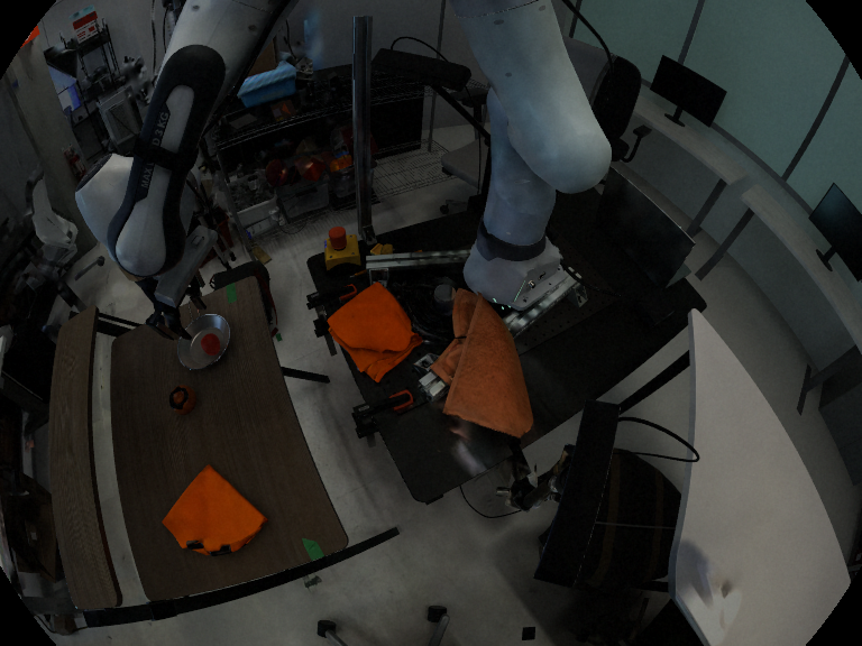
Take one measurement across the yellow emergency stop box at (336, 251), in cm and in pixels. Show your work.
True span ~ 7.7 cm
Edge pixels: (324, 253), (359, 248)
Span in pixels = sqrt((359 - 324)**2 + (253 - 248)**2) = 35 px
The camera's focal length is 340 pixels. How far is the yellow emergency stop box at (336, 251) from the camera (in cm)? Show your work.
Distance from the camera = focal length * true span / span in pixels = 340 * 7.7 / 35 = 74.8 cm
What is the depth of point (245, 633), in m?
0.727
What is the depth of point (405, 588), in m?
0.914
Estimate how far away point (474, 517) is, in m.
1.073
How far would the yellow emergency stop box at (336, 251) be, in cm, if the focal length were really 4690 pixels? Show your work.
Distance from the camera = focal length * true span / span in pixels = 4690 * 7.7 / 35 = 1031.8 cm
